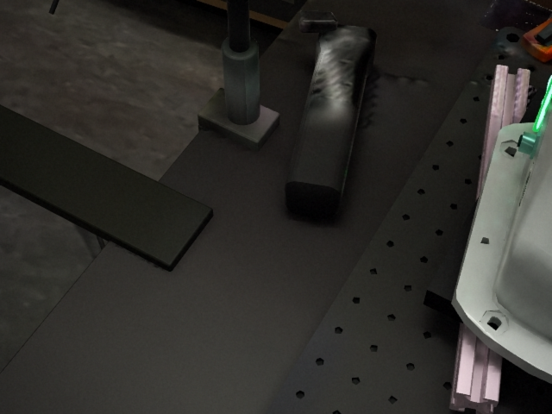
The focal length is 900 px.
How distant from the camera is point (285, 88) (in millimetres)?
717

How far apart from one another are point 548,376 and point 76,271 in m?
1.087

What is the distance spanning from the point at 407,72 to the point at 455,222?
156mm

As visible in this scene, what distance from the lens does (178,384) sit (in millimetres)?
573

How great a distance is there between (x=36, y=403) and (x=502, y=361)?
0.288 metres

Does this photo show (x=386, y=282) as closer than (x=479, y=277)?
No

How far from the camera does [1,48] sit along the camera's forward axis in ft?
5.836

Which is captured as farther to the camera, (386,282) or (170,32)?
(170,32)

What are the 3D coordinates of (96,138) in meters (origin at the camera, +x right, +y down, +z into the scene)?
(-0.328, -0.125, 1.648)

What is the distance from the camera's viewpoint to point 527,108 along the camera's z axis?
65.7 centimetres

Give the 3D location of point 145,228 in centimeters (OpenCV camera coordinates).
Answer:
(-9.1, 1.5, 63.1)

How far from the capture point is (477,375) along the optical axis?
544 millimetres

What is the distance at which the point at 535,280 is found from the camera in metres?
0.504

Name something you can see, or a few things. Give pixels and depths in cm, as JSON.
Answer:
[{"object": "black elongated box", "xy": [346, 67], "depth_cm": 68.2}]

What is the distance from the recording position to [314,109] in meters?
0.659

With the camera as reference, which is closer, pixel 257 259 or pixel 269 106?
pixel 257 259

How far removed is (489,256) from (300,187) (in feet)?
0.456

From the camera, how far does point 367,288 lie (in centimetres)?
59.9
